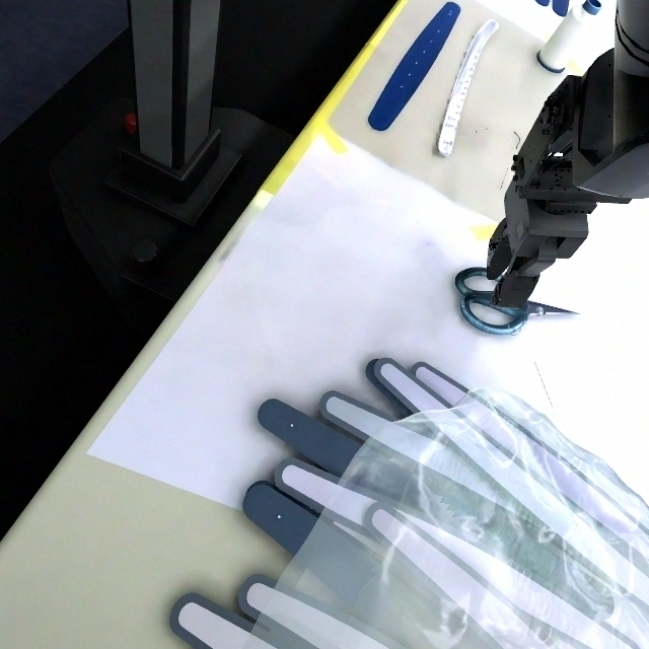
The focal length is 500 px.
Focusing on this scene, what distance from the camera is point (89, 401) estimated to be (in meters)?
1.16

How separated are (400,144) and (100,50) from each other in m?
1.41

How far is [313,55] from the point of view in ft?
6.27

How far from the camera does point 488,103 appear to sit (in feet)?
2.66

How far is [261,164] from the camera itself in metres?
1.23

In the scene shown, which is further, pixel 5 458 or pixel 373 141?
pixel 5 458

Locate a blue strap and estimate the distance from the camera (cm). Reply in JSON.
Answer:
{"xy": [421, 54], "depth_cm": 81.3}

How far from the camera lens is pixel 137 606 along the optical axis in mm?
397

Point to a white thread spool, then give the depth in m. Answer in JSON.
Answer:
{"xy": [582, 14], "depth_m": 0.823}

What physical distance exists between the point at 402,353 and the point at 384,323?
0.04 m

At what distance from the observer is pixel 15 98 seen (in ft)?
4.82

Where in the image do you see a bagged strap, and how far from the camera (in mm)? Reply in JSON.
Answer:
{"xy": [260, 498], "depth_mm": 441}

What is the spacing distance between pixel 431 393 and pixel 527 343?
0.564ft

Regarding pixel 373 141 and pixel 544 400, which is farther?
pixel 373 141

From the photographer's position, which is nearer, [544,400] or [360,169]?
[544,400]

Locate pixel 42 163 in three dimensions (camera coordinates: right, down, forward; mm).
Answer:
(-789, -449, 1393)

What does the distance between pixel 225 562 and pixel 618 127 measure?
0.43 m

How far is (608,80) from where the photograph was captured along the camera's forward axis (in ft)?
1.13

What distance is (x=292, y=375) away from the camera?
20.33 inches

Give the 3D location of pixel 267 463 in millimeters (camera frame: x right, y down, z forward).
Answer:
(-54, 132, 471)
